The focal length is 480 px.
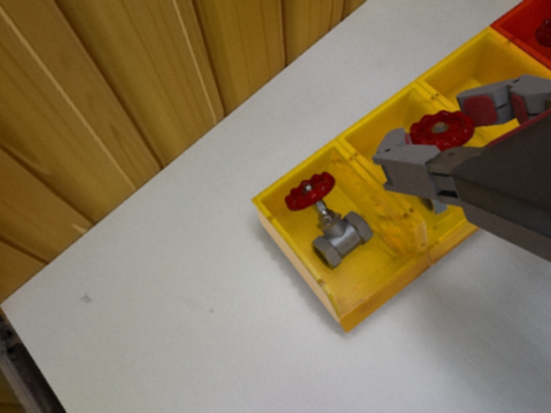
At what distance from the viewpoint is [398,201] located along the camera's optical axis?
0.518m

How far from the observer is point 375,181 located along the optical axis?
538mm

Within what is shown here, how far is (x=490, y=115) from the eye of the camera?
0.474 metres

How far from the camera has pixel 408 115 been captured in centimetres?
61.8

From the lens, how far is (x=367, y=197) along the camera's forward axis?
21.89 inches

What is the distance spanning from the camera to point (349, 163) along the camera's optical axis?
1.781ft

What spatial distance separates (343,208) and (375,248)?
63 mm

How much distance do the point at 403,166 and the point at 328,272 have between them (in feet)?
0.658

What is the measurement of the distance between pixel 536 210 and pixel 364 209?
1.051 feet

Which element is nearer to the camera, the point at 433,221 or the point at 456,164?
the point at 456,164

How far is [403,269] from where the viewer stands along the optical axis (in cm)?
52.9

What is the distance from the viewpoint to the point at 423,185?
0.403 meters

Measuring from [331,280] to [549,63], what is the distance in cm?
35.2

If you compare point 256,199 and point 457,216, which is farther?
point 457,216

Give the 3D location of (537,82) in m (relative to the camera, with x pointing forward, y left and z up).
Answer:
(0.429, -0.227, 0.107)

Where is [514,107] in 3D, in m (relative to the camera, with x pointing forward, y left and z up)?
(0.441, -0.213, 0.088)

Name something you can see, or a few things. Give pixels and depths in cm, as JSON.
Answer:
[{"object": "gate valve", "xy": [333, 231], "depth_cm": 54.7}]

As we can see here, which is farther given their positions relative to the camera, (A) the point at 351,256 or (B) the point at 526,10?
(B) the point at 526,10
